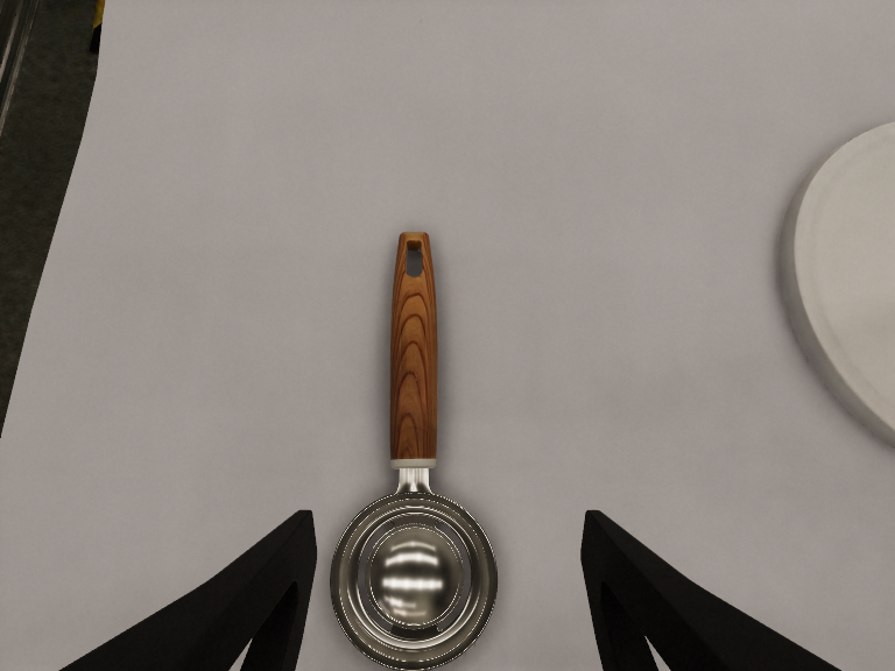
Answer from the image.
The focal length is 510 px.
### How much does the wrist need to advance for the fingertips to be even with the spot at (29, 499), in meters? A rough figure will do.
Around 0.11 m forward.

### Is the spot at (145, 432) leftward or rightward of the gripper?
Left, judging by the image.

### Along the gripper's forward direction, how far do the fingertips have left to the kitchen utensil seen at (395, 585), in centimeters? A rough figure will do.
The kitchen utensil seen at (395, 585): 8 cm.

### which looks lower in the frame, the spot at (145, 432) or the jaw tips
In the frame, the jaw tips appear lower than the spot at (145, 432).

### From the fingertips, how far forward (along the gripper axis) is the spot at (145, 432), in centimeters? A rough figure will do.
The spot at (145, 432) is 13 cm ahead.

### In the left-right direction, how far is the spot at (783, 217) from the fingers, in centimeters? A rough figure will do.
For the spot at (783, 217): 19 cm right.

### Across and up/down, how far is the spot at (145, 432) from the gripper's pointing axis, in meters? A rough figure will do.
To line the gripper up with the spot at (145, 432) in its own frame, it should move 0.15 m left and 0.05 m down.

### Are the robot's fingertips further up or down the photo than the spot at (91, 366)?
The robot's fingertips are further down in the photo.

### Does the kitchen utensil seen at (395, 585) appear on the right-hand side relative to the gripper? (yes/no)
No

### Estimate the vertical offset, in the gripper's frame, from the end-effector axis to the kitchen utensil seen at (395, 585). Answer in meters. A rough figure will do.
The gripper should go 0.11 m down.

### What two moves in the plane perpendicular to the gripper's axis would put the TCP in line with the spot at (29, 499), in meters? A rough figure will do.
It's 0.20 m left and 0.08 m down in the gripper's frame.

